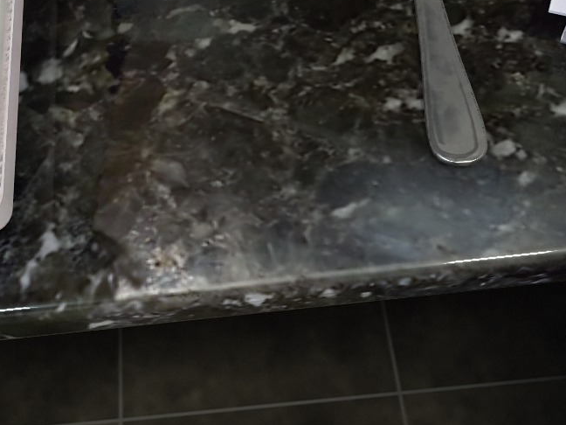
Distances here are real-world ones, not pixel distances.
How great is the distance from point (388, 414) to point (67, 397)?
1.514ft

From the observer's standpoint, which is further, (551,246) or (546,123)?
(546,123)

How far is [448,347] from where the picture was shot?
1080 millimetres

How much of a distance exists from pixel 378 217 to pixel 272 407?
816 millimetres

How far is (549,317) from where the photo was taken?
110.3 centimetres

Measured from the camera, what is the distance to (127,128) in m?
0.291

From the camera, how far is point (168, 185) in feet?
0.910

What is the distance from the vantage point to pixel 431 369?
1064mm

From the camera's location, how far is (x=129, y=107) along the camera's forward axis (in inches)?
11.67

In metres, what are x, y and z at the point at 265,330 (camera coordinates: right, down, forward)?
(-0.026, 0.176, 1.095)

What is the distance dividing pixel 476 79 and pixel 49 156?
173 mm

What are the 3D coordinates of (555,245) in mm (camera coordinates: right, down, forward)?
(95, 12, 263)

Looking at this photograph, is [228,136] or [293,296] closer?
[293,296]

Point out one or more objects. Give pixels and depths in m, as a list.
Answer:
- steel table knife (450, 96): 0.293 m

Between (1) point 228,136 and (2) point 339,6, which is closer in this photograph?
(1) point 228,136

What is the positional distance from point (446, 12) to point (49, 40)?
0.561 ft

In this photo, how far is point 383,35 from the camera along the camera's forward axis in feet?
1.030

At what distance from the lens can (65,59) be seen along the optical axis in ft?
1.017
